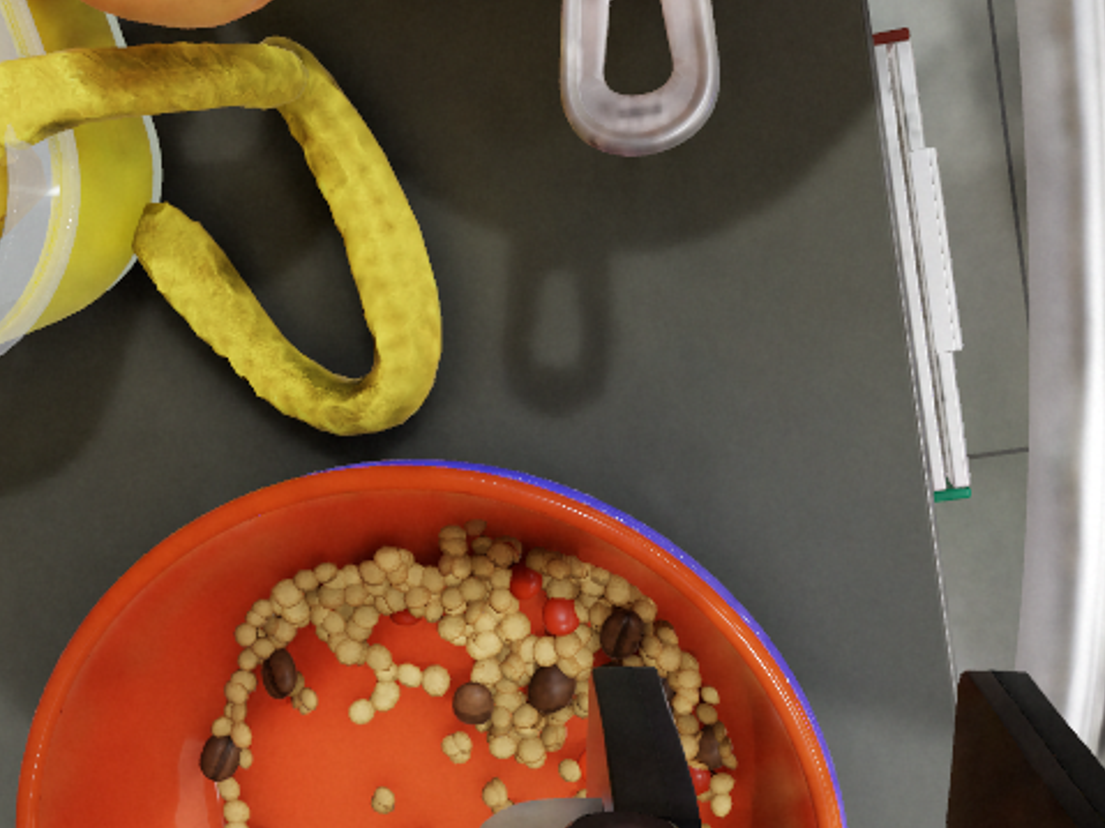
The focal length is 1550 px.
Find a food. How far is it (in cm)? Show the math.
Position in the image: (492, 697)
Opposite edges: (475, 660), (564, 740)
Span in the image = sqrt((564 - 475)^2 + (740 - 660)^2) = 120 px
Actual span ≈ 2.2 cm
Distance from the camera = focal length * actual span / span in the image = 1550 * 2.2 / 120 = 28.4 cm
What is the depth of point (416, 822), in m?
0.299
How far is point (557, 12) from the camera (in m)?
0.282
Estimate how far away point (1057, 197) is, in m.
0.348
